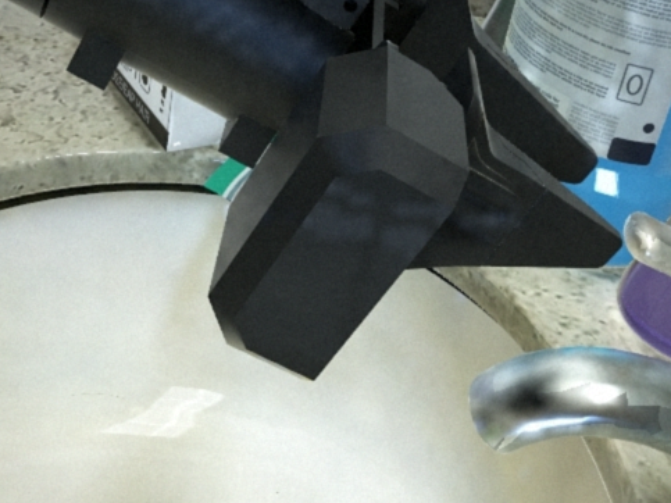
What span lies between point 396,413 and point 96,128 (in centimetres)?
21.0

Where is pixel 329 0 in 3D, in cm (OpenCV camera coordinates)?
(-0.1, -5.6, 23.8)

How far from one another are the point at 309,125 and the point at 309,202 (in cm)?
1.7

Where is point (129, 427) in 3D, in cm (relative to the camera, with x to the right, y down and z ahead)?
(-10.3, 8.8, 53.3)

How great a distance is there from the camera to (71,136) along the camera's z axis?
1.721 feet

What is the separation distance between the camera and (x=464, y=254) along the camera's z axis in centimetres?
26.9

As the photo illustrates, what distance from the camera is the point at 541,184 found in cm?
25.9

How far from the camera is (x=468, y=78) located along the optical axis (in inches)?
9.17

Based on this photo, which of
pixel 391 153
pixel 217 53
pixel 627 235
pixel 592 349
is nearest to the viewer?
pixel 391 153

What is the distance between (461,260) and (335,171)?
8.9cm

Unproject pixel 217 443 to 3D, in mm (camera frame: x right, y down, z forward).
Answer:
(-60, 98, 539)

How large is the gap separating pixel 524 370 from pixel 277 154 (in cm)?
14.0

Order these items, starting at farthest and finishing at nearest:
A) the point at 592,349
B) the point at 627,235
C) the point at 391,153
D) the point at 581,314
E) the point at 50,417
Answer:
the point at 50,417
the point at 581,314
the point at 592,349
the point at 627,235
the point at 391,153

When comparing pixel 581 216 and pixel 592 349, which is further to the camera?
pixel 592 349

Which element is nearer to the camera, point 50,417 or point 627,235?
point 627,235

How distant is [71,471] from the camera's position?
1.669ft

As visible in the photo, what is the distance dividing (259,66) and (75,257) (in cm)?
31.4

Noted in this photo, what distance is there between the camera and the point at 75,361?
535 mm

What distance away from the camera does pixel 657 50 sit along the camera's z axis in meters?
0.438

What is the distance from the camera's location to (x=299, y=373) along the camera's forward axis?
0.712 feet

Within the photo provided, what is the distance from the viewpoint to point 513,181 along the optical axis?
0.254 metres

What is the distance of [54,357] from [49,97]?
0.438ft

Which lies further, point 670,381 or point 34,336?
point 34,336
